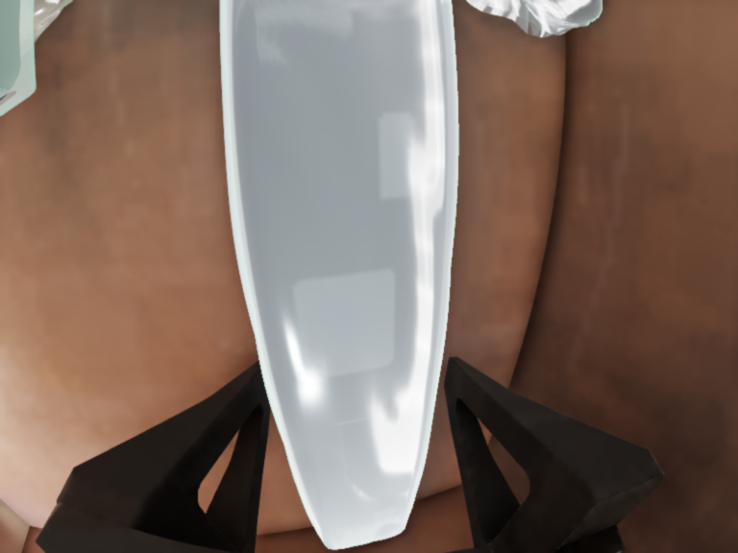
Prompt: Which lies at a shorter distance from the camera: the spot at pixel column 597, row 486 or the spot at pixel column 519, row 375?
Response: the spot at pixel column 597, row 486

Prompt: How far away does the spot at pixel column 658, row 227 sit from the point where this was shot?
Response: 8.0 centimeters

Prompt: Camera-to-spot at pixel column 154, row 311 range?
Response: 9.6 centimeters

Prompt: Between the spot at pixel column 545, row 174 and the spot at pixel column 30, row 219, which is further from where the shot was taken?
Response: the spot at pixel column 545, row 174

Prompt: Calculate the distance from the spot at pixel column 471, row 322 to the spot at pixel column 545, row 174.
Response: 6.7 centimeters

